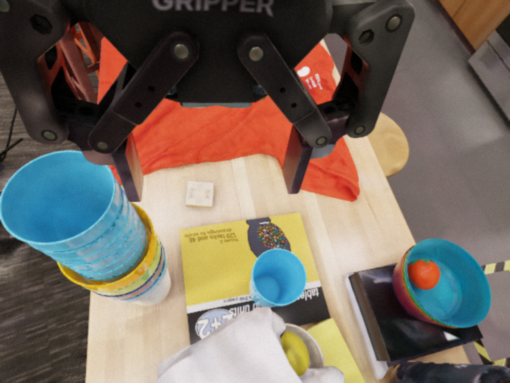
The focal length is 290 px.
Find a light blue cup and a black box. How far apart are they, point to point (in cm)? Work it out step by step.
Light blue cup: pixel (71, 208), depth ≈ 26.9 cm
Black box: pixel (378, 294), depth ≈ 46.8 cm
Offset in the image plane ≈ 39.4 cm
Depth offset = 46.8 - 26.9 = 19.9 cm
Total distance = sqrt(offset in the image plane^2 + depth offset^2) = sqrt(39.4^2 + 19.9^2) = 44.1 cm
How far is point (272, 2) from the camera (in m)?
0.097
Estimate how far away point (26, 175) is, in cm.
21.5
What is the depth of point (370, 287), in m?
0.471
